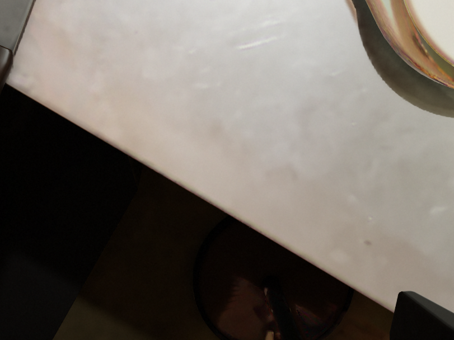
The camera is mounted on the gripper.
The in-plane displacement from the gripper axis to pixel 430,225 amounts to 16.8 centimetres right and 9.6 centimetres down.
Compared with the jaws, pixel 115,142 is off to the left.
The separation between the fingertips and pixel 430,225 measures 26.0 centimetres.
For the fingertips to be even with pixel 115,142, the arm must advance 18.7 centimetres.
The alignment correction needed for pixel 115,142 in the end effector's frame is 3.1 centimetres left and 4.4 centimetres down.
